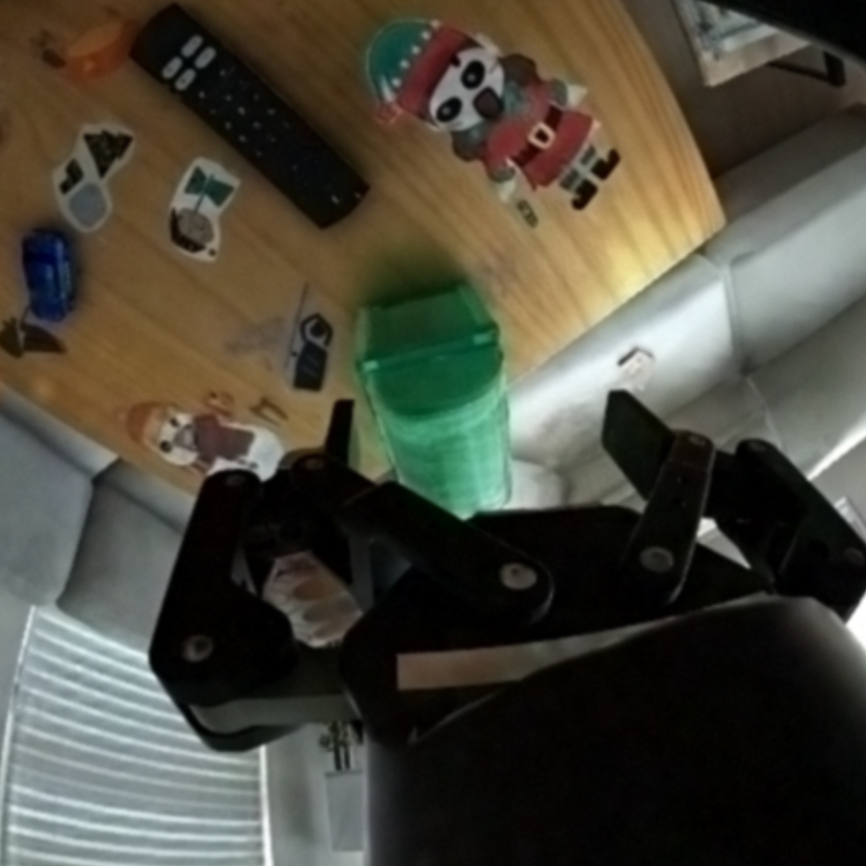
> To aim at the black remote control located at (267, 145), must I shift up or down in what my camera sees?
Head up to aim at the black remote control located at (267, 145).
> Looking down the gripper's axis, how far ahead of the tips is the black remote control located at (267, 145)?
That'd be 101mm.
> Would the gripper have to move left or right to meet the black remote control located at (267, 145)?
Left, judging by the image.
> How distant is the green container located at (463, 445) from the gripper fingertips?
Roughly 95mm.
